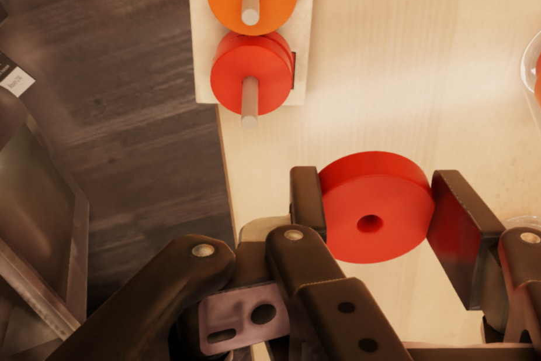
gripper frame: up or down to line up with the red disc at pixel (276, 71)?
up

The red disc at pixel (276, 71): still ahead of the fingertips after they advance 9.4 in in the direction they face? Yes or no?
no

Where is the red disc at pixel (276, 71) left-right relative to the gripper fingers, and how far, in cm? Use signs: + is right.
-2.4

